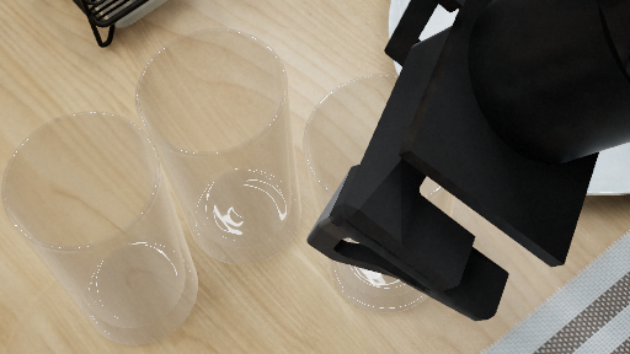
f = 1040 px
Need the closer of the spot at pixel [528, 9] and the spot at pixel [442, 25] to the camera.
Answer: spot at pixel [528, 9]
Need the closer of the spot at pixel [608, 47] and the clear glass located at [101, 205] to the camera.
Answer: spot at pixel [608, 47]
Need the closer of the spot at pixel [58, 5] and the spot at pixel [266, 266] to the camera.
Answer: spot at pixel [266, 266]
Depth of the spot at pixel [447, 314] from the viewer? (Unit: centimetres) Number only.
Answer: 47.9
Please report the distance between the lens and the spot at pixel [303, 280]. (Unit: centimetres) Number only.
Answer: 49.2
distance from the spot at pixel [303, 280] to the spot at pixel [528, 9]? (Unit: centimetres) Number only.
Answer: 22.6
